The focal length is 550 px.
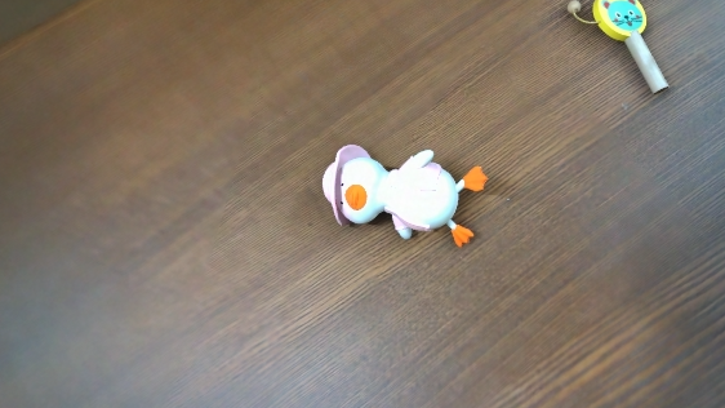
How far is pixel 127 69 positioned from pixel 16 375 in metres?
0.270

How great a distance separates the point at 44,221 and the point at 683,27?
583mm

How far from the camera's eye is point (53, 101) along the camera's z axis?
502mm

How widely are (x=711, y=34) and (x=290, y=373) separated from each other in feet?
1.529

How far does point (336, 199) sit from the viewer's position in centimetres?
42.7

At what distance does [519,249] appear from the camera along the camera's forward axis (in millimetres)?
438

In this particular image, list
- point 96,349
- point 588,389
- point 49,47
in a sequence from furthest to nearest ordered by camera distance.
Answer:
1. point 49,47
2. point 96,349
3. point 588,389

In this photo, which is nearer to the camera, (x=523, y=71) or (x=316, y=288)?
(x=316, y=288)

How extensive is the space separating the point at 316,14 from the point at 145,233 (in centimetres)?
24.7

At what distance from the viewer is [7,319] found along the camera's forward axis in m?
0.452

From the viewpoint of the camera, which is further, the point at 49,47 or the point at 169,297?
the point at 49,47

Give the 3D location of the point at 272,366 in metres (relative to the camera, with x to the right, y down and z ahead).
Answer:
(-0.069, 0.125, 0.428)

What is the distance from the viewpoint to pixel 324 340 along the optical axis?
16.93 inches

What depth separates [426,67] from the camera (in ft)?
1.596

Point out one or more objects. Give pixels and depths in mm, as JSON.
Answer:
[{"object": "white duck toy", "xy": [423, 202], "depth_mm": 404}]

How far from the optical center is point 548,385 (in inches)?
16.14

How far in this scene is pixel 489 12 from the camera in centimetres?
49.7

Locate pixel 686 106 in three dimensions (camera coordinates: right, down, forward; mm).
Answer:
(279, -84, 461)
